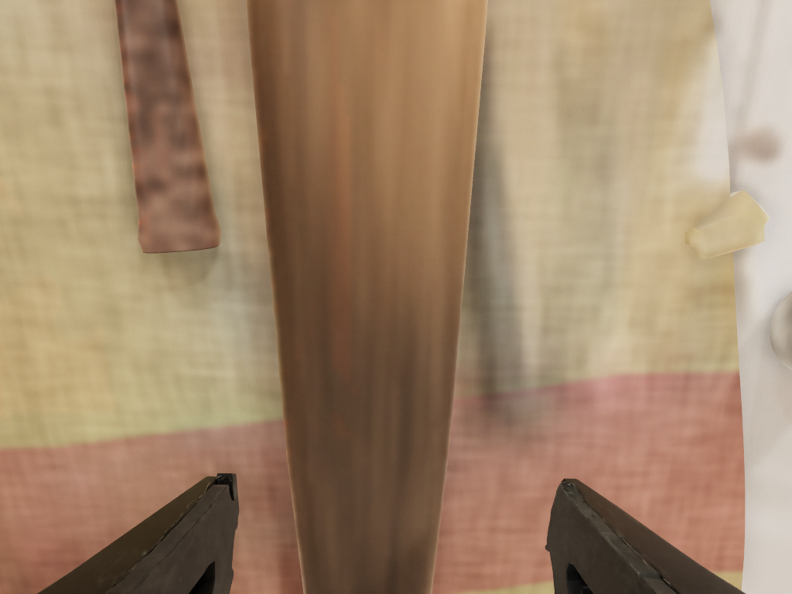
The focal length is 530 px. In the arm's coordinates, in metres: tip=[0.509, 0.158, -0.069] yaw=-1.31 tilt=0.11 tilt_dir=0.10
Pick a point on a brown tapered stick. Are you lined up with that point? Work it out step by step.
Brown tapered stick: pixel (151, 58)
Where the gripper would land: (391, 444)
Error right in the picture ≈ -0.049 m
Error up in the picture ≈ 0.076 m
Picture right, in the arm's axes = (cos(yaw), sin(yaw)) = (cos(-1.31), sin(-1.31)) = (0.258, -0.966)
Picture up, in the arm's axes = (-sin(yaw), cos(yaw)) = (0.966, 0.258)
Move = error right × picture right + error up × picture up = -0.049 × (0.258, -0.966) + 0.076 × (0.966, 0.258) = (0.061, 0.067) m
Goal = tip + move = (0.509, 0.158) + (0.061, 0.067) = (0.570, 0.225) m
Length of the move = √(0.061² + 0.067²) = 0.091 m
Lined up (within 0.02 m)? 0.091 ≥ 0.02, so no
